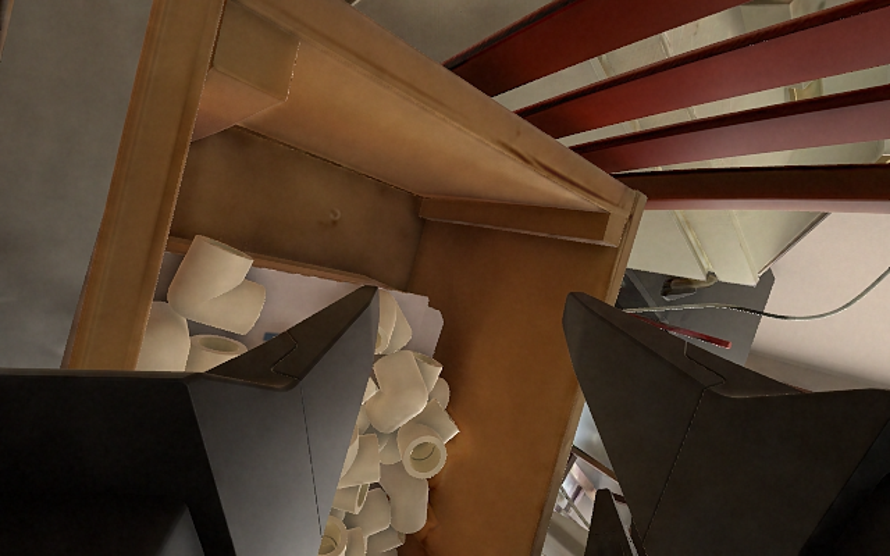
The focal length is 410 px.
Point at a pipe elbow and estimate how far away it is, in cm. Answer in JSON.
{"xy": [383, 406], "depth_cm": 30.7}
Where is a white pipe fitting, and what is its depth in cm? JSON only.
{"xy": [214, 273], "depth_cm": 23.0}
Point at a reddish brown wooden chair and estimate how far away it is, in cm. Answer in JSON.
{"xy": [833, 117], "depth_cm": 20.5}
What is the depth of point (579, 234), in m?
0.307
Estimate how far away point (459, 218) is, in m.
0.420
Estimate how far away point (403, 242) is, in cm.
48.4
